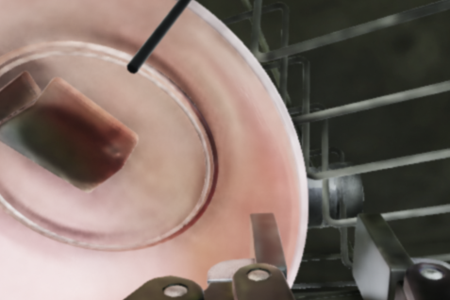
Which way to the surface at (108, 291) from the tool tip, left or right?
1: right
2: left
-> 2
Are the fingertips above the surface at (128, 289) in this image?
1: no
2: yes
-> 2
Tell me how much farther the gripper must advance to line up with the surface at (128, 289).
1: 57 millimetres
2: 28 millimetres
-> 2
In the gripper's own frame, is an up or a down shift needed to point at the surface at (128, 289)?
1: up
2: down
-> 2
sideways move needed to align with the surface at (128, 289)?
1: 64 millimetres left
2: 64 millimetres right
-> 1
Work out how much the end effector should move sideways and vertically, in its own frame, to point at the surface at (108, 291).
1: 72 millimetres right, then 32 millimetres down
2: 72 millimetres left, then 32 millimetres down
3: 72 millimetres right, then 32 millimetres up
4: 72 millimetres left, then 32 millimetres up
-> 2
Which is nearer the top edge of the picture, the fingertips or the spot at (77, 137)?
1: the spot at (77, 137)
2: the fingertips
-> 1
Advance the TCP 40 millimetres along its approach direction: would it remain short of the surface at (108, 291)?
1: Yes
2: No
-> 2
